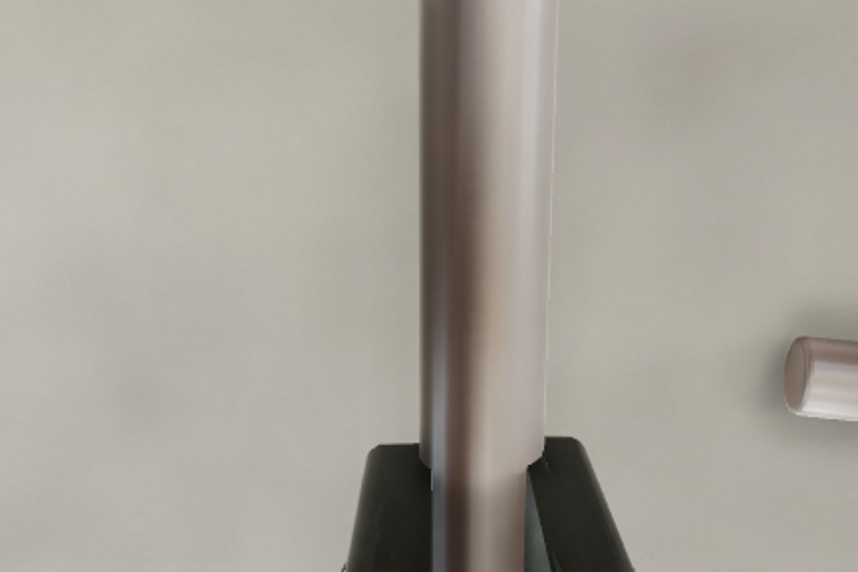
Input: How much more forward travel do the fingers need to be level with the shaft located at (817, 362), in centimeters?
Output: 3.6 cm.
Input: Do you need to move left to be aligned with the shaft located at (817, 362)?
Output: No.
